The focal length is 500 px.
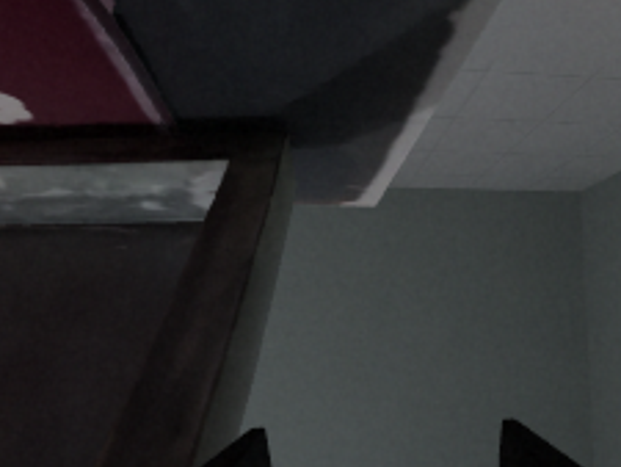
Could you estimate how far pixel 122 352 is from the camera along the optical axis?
0.247 m

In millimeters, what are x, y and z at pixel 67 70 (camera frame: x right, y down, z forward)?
(-102, -69, 253)

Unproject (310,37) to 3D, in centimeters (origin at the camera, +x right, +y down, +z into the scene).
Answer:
(0.4, -7.7, 21.7)

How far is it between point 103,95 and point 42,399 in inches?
5.77

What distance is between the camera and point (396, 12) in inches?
7.74

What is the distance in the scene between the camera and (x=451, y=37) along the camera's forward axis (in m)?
0.209

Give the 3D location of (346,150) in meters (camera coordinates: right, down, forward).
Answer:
(0.030, -0.052, 0.343)

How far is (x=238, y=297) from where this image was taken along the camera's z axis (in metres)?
0.209

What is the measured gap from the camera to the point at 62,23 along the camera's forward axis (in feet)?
0.711

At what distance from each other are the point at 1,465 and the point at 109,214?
158mm

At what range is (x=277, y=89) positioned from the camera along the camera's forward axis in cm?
26.4

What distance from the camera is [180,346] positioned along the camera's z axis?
19.1 cm

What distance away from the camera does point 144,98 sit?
10.89 inches

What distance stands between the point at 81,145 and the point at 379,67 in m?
0.191

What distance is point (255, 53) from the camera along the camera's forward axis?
9.14 inches
